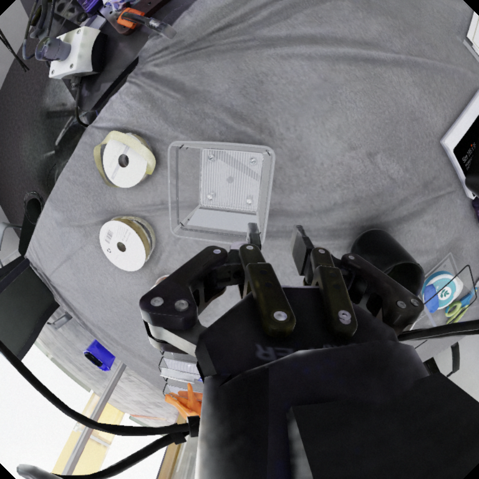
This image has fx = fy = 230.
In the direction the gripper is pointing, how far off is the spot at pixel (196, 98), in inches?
6.0 in along the approach axis.
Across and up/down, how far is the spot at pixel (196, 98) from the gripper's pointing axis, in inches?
Move 3.4 in to the left and 5.0 in up.
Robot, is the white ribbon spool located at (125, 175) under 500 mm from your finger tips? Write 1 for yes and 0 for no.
1
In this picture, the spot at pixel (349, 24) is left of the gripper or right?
Right for the spot at pixel (349, 24).
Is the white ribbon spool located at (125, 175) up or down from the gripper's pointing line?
It's up.
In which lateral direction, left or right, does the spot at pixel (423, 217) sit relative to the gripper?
It's right for the spot at pixel (423, 217).
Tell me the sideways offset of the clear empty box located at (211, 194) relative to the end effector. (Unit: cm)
6.5 cm to the left.
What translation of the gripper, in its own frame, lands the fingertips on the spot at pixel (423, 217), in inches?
In the gripper frame, the offset from the fingertips to the spot at pixel (423, 217) is 10.2 in to the right, 0.6 in down and 4.1 in forward.
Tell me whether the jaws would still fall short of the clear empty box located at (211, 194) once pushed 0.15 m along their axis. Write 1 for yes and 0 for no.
0
